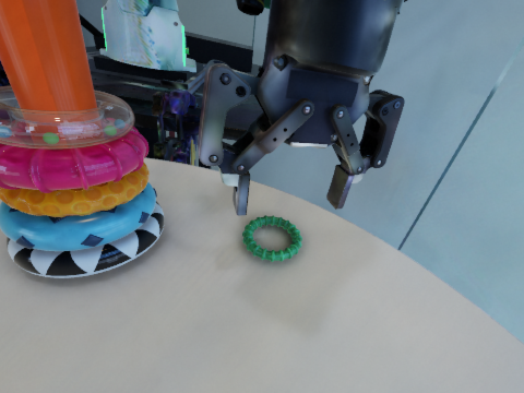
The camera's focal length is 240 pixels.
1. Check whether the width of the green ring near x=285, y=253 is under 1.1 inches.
nope
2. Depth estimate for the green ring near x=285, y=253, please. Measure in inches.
9.2
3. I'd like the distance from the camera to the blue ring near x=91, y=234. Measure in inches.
6.5
